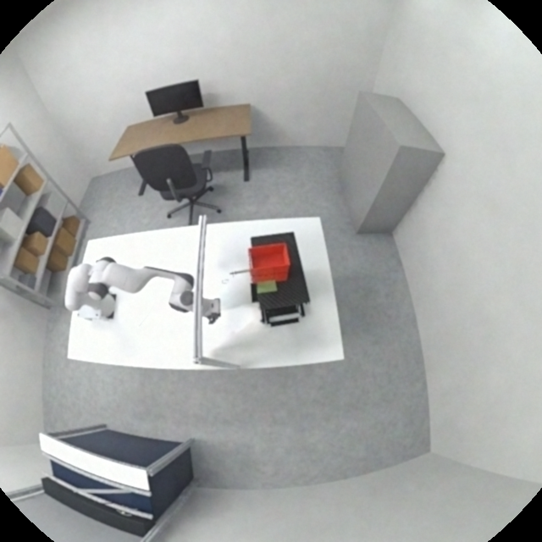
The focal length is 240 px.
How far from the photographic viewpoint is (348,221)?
8.143 feet

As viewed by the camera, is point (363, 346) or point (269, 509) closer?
point (269, 509)

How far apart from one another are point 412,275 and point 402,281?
13.7 centimetres

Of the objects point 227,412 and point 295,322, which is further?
point 227,412

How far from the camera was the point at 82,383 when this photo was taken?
5.704 ft

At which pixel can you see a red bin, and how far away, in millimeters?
(268, 261), 1063 millimeters

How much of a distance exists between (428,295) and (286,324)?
1436mm

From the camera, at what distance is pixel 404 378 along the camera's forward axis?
179.7 centimetres

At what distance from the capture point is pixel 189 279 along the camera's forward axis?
103.9cm

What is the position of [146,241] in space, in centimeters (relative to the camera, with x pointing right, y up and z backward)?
(-88.7, 20.8, -153.3)

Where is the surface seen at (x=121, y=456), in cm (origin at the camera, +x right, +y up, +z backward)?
(-100.3, -124.1, -103.7)

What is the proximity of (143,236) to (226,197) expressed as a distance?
4.239ft

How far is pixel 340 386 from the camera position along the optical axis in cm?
180.5

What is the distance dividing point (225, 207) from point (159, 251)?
1.229 meters

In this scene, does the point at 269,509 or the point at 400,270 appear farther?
the point at 400,270

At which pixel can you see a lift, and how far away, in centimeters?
(286, 297), 107.3 centimeters

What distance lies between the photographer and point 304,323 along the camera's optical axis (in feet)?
4.272

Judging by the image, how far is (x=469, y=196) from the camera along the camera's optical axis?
120.7 centimetres

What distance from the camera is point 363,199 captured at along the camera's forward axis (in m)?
2.082
